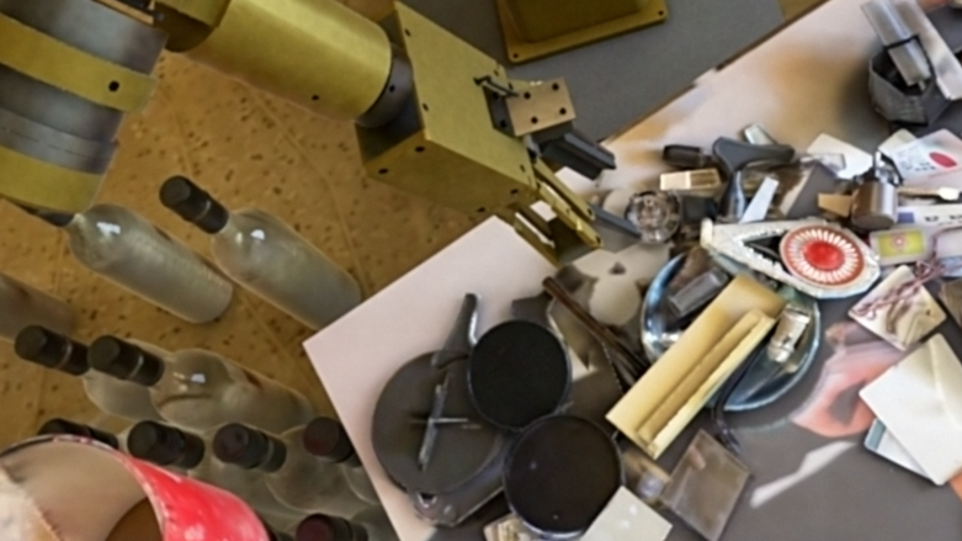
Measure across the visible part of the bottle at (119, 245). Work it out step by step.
Actual size ≈ 7.4 cm
Edge pixels: (103, 277), (136, 213)
Size in pixels = √((136 - 103)² + (277 - 213)²) = 72 px
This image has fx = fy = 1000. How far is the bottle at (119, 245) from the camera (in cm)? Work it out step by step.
Distance = focal length · actual size / size in pixels = 1000 · 7.4 / 72 = 102.8 cm
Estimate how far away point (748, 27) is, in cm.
115.9
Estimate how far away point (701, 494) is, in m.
0.637
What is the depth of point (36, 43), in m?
0.335
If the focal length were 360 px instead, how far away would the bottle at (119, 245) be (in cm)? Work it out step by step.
Distance = focal length · actual size / size in pixels = 360 · 7.4 / 72 = 37.0 cm
